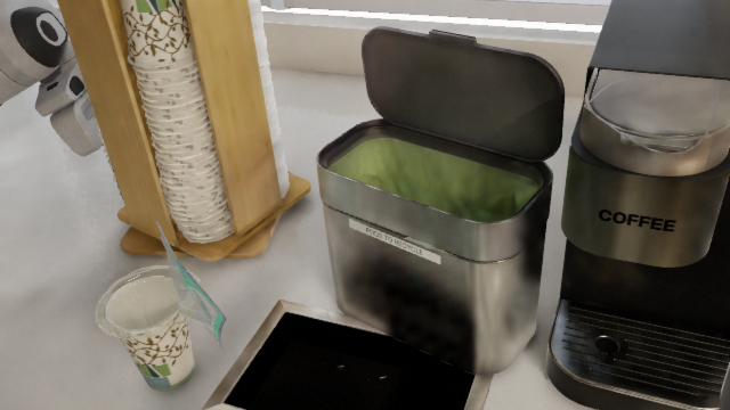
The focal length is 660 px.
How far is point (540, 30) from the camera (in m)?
1.298
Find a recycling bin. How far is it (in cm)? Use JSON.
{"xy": [423, 232], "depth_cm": 66.6}
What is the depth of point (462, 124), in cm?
72.8
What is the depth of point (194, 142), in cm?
85.3
